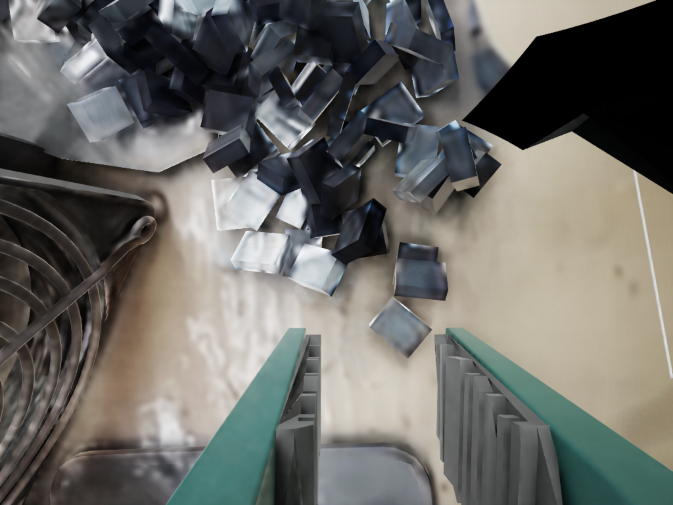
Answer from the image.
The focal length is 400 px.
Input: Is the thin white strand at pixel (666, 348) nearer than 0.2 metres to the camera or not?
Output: Yes
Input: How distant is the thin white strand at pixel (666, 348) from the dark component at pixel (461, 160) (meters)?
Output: 0.079 metres
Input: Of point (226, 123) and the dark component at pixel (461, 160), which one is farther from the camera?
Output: Point (226, 123)
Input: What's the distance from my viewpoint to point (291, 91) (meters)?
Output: 0.097 metres
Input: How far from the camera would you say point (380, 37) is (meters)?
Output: 0.109 metres
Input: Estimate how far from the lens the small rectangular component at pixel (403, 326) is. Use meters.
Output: 0.105 metres
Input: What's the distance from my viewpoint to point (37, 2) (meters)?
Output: 0.107 metres
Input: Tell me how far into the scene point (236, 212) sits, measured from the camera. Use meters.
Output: 0.105 metres
